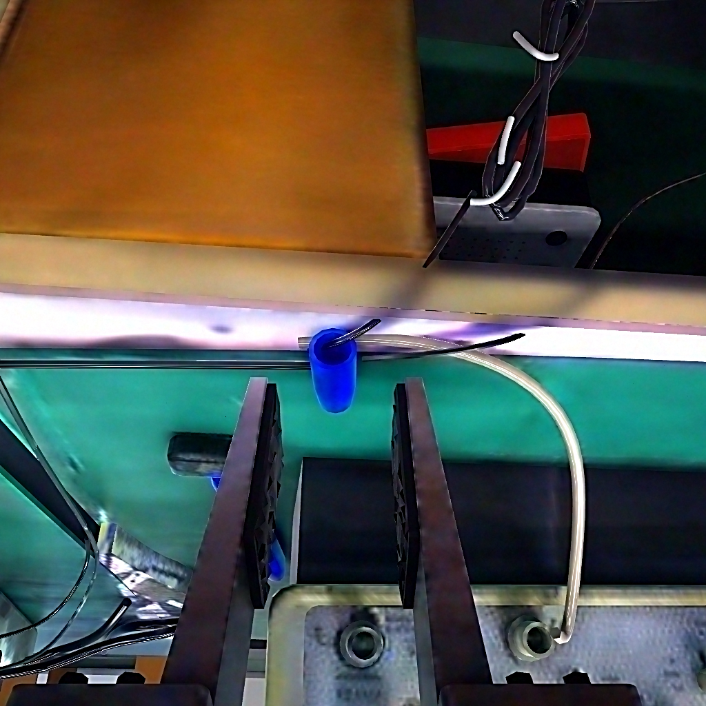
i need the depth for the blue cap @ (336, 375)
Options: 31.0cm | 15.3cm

15.3cm

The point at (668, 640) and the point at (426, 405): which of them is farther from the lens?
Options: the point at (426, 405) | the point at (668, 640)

the point at (668, 640)

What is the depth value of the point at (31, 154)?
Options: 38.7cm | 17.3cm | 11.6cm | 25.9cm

17.3cm

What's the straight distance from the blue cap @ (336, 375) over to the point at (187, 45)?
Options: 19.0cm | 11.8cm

11.8cm

